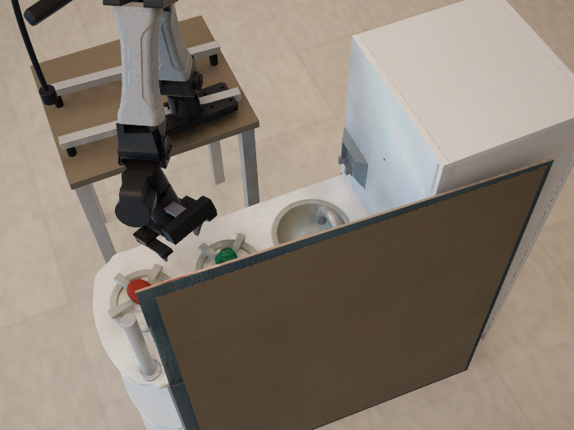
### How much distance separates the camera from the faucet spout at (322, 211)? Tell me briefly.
Estimated at 1.33 m.

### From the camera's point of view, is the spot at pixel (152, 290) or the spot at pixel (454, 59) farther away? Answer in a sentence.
That's the spot at pixel (454, 59).

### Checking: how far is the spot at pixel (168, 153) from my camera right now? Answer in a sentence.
Its depth is about 1.18 m.

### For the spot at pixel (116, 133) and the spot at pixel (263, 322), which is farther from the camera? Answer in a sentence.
It would be the spot at pixel (116, 133).

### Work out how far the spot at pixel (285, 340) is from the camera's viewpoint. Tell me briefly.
About 1.33 m.

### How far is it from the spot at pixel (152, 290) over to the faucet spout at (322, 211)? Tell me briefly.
approx 0.39 m

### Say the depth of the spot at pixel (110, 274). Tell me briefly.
About 1.44 m.

